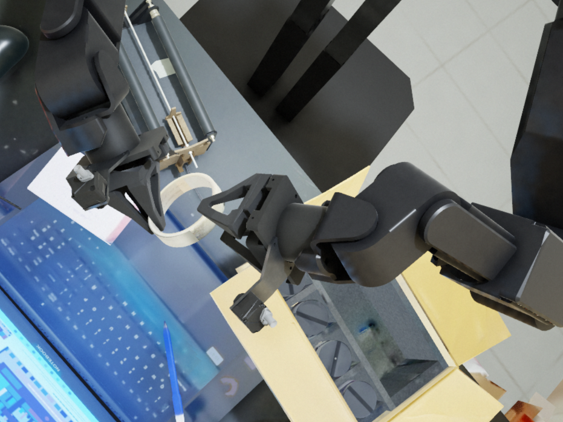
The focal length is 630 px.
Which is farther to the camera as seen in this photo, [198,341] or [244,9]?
[244,9]

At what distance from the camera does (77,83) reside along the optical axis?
0.603 meters

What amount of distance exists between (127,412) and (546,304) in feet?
1.817

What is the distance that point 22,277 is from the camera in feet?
2.794

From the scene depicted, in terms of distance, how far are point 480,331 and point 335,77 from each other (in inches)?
37.18

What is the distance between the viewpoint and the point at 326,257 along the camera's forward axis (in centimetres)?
57.2

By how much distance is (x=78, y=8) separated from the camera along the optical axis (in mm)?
636

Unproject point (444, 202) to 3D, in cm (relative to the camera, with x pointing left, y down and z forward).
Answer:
(-13.8, -0.7, 53.6)

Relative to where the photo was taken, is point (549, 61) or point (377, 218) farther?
point (549, 61)

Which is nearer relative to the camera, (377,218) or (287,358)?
(377,218)

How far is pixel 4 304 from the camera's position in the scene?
0.833 meters

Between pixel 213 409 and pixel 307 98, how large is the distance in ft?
2.593

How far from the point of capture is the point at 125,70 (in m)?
0.884

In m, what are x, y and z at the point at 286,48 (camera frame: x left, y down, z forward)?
(-0.010, -0.347, 1.351)

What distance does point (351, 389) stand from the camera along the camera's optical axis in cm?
86.8

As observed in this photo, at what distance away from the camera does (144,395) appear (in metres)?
0.867

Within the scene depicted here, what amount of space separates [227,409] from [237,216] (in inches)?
17.08

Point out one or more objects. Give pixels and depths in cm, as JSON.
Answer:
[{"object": "blue pen", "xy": [176, 397], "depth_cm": 86.8}, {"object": "cream tape roll", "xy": [190, 179], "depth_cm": 71.8}]
